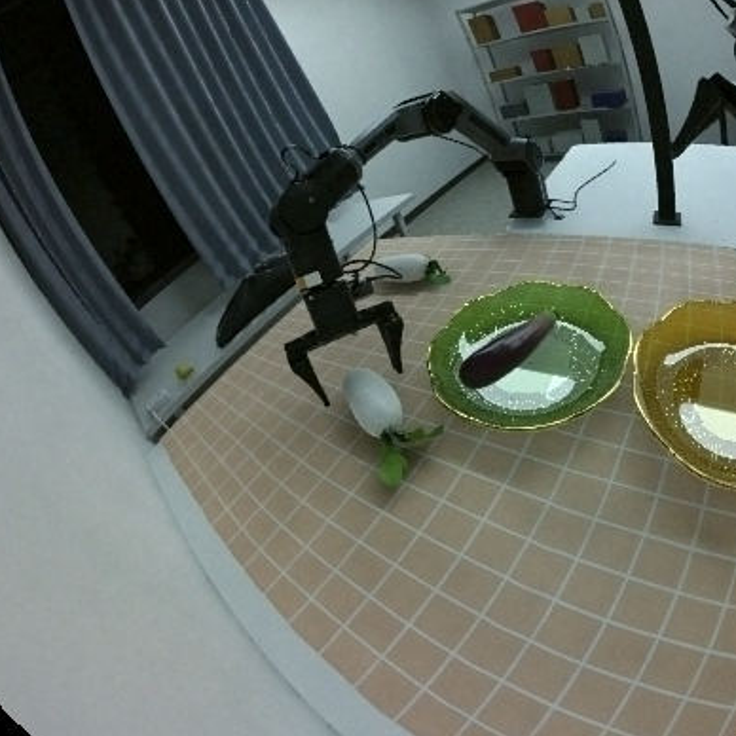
Relative to the camera, the green plate located at (x=522, y=399) sits at a depth of 38cm.
Along the camera's viewing axis, the white radish located at (x=382, y=422) is 41cm out.
The camera is separated from the purple eggplant located at (x=520, y=346) by 40cm.
The camera sees the surface at (x=721, y=492) at a depth of 20cm.
The distance of the purple eggplant located at (x=520, y=346) from the white radish located at (x=382, y=422) is about 18cm.
Measured from the camera, the amber yellow plate located at (x=723, y=399) is 25cm away.
